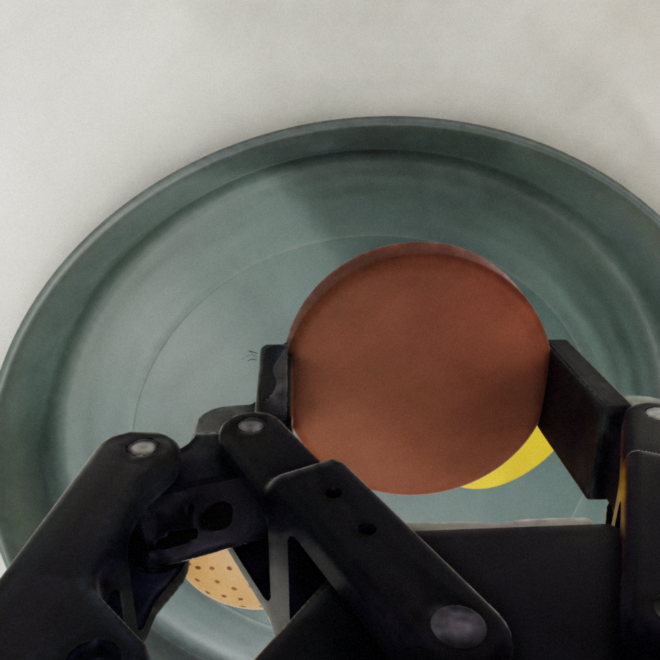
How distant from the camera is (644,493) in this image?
9.6 centimetres

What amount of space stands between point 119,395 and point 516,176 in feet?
0.491

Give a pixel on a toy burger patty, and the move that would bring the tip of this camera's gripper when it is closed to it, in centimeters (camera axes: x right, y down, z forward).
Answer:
(414, 406), offset (0.0, 0.9, -1.1)

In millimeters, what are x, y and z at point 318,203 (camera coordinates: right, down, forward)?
(-4, -40, 216)

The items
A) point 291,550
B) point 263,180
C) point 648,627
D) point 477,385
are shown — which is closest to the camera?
point 648,627

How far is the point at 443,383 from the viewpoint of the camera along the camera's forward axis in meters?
0.161

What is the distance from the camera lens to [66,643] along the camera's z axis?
7.7 centimetres

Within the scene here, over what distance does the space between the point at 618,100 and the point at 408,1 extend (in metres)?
0.074

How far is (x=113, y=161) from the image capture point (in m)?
0.216

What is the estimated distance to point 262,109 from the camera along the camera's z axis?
0.213 m

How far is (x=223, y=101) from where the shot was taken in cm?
21.2

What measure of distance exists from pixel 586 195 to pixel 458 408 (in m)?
0.081

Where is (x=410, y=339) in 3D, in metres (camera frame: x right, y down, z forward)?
(0.018, 0.002, 0.156)

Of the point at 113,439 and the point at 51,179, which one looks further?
the point at 51,179

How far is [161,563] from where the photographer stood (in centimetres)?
11.8

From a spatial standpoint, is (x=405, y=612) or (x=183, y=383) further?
(x=183, y=383)

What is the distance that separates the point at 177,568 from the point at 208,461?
0.064 ft

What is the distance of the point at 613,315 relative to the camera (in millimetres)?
236
